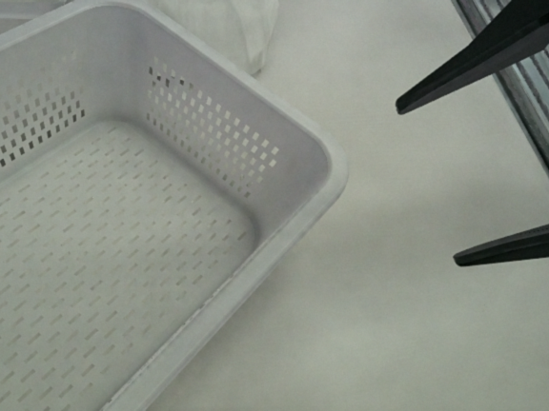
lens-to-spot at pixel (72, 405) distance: 359 mm.
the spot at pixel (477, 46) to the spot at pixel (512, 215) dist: 400 mm.
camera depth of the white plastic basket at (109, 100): 486 mm.
